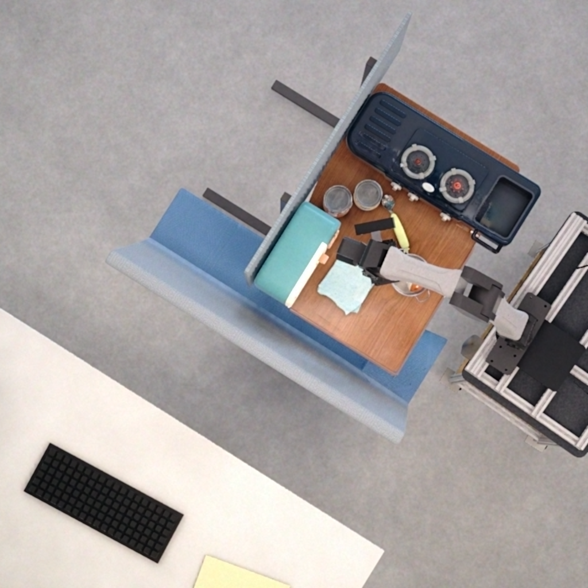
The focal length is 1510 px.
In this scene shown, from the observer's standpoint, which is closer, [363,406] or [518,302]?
[363,406]

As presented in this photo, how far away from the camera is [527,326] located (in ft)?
11.398

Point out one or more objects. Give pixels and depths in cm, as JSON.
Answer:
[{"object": "keyboard", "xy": [138, 521], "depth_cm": 354.3}, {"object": "tomato can", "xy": [339, 199], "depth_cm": 357.7}, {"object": "spoon", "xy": [389, 201], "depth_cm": 364.9}, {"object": "dark toy stove", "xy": [425, 165], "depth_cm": 361.1}]

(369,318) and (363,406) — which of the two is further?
(369,318)

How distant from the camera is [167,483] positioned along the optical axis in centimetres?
356.6

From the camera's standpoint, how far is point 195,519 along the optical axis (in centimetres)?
356.0

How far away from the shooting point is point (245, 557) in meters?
3.555

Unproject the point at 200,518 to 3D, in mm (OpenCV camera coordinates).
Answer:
(-221, 529, 3561)

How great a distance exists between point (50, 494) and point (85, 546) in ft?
0.490

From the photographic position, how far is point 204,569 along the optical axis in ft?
11.627

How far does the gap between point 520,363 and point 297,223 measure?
2.097 ft

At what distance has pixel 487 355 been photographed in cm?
360.3

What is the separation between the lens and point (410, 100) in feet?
12.054

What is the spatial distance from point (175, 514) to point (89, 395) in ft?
1.132

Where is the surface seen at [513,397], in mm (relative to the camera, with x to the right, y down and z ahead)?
(528, 248, 3642)

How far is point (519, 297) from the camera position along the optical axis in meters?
3.641

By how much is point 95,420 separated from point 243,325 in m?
0.432
